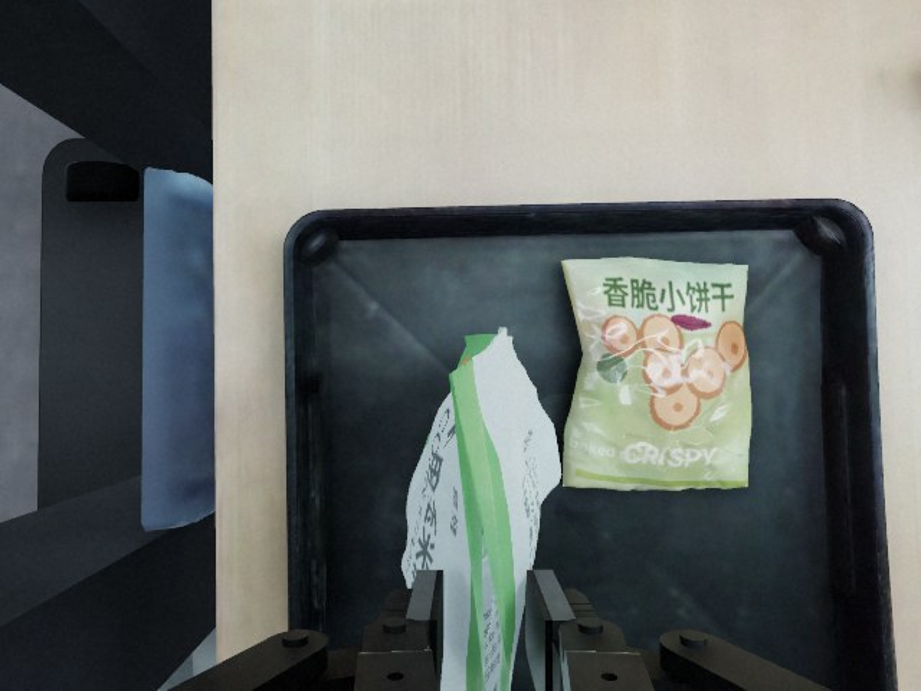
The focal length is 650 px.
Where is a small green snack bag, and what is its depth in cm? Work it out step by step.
Pixel: (643, 349)
Endpoints: (655, 259), (657, 489)
Size in pixels = sqrt((657 - 655)^2 + (489 - 259)^2) = 230 px
Real size: about 11.2 cm
Depth = focal length * real size / size in pixels = 650 * 11.2 / 230 = 31.7 cm
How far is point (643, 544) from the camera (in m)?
0.332
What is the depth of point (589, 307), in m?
0.316
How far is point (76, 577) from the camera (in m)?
0.439
